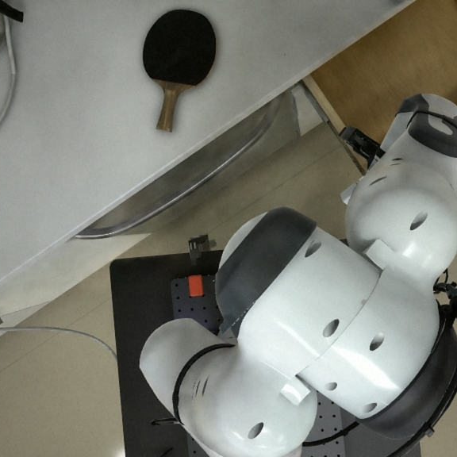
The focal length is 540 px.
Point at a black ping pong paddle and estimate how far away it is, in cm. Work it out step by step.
Position in the image: (184, 59)
Edge pixels: (143, 48), (199, 84)
Span in the image = √((199 - 143)² + (84 - 48)²) = 67 px
Physical span ≈ 14.1 cm
Depth = focal length · physical span / span in the image = 540 · 14.1 / 67 = 113.6 cm
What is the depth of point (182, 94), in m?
1.120
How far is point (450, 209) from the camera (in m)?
0.450
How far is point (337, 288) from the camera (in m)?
0.408
